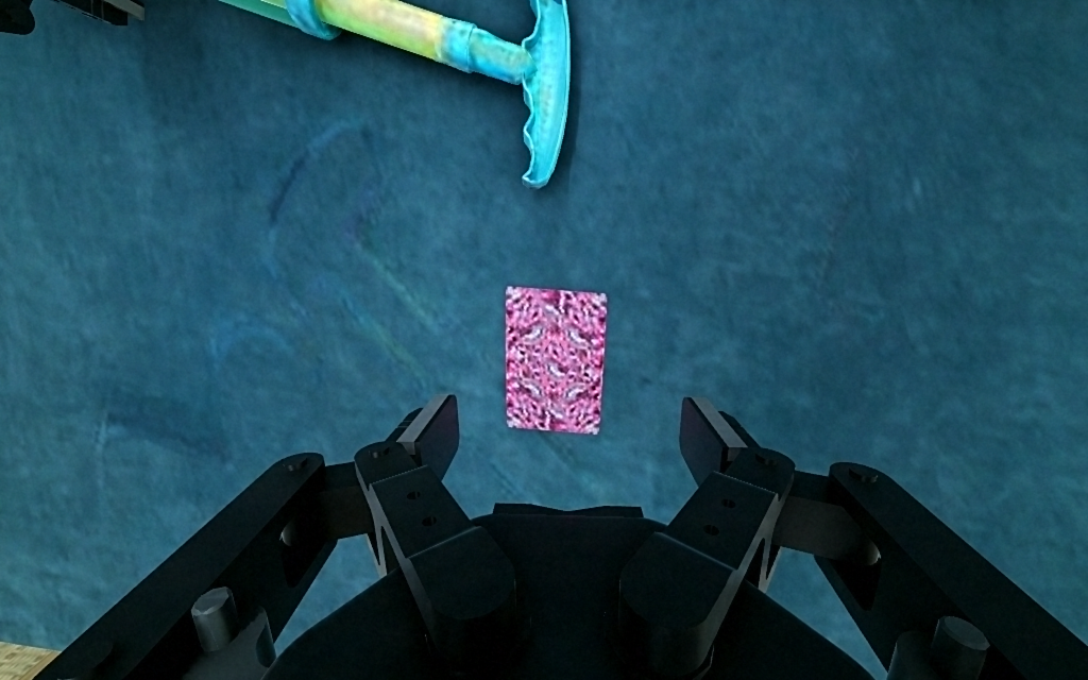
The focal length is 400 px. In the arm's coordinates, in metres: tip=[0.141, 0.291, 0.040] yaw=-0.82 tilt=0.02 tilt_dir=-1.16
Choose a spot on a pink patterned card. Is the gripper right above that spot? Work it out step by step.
Pink patterned card: at (563, 401)
Spot straight below the gripper: (565, 349)
Error right in the image ≈ -0.002 m
Error up in the image ≈ -0.033 m
Image right, in the arm's axes = (cos(yaw), sin(yaw)) = (cos(-0.82), sin(-0.82)) = (0.682, -0.731)
Image up, in the arm's axes = (-sin(yaw), cos(yaw)) = (0.731, 0.682)
Move = error right * image right + error up * image up = -0.002 * (0.682, -0.731) + (-0.033) * (0.731, 0.682) = (-0.025, -0.021) m
New position = tip + move = (0.141, 0.291) + (-0.025, -0.021) = (0.116, 0.270) m
Distance to move = sqrt((-0.025)^2 + (-0.021)^2) = 0.033 m
Lined up (within 0.02 m)? 0.033 >= 0.02, so no
